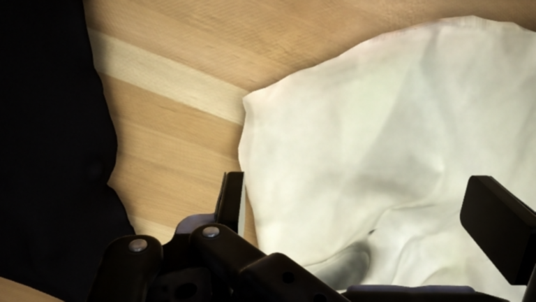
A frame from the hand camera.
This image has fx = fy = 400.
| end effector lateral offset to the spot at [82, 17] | Left by 14.1 centimetres |
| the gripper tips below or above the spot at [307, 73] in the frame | Below |
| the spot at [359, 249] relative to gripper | Right by 4.2 centimetres, down by 12.8 centimetres, forward by 11.9 centimetres |
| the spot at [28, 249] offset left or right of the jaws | Left by 19.1 centimetres |
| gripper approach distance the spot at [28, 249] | 7.0 centimetres |
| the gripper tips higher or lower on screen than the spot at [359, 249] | Higher |
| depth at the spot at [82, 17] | 23.5 centimetres |
